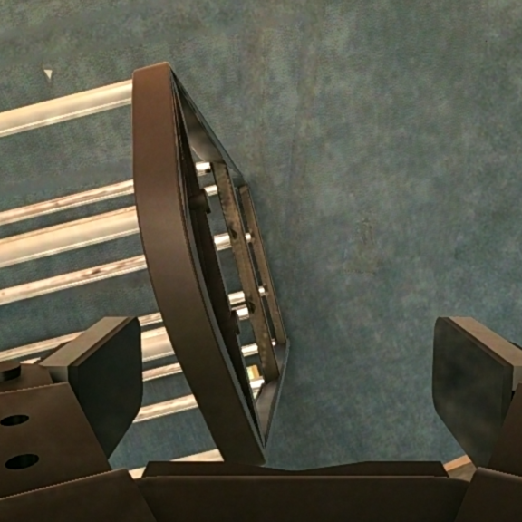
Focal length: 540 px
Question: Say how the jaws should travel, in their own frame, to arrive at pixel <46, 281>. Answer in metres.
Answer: Using the gripper's own axes, the move from the fingertips to pixel <46, 281> is 0.18 metres to the left, 0.03 metres down and 0.28 metres forward.

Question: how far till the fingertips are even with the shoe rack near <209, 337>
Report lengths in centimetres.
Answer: I'd say 5 centimetres.

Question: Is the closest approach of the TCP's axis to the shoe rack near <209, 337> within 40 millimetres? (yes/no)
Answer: Yes.

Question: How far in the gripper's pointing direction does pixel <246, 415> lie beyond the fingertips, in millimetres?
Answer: 65 millimetres along the approach axis.

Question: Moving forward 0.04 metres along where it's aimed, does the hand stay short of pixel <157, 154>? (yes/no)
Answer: Yes.

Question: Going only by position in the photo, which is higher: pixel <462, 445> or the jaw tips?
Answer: The jaw tips are higher in the photo.

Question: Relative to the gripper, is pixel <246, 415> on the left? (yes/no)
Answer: Yes.

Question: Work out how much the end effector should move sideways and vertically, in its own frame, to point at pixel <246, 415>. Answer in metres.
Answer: Shift 0.01 metres to the left and 0.04 metres down.

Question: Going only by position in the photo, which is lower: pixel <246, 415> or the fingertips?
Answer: In the photo, pixel <246, 415> appears lower than the fingertips.

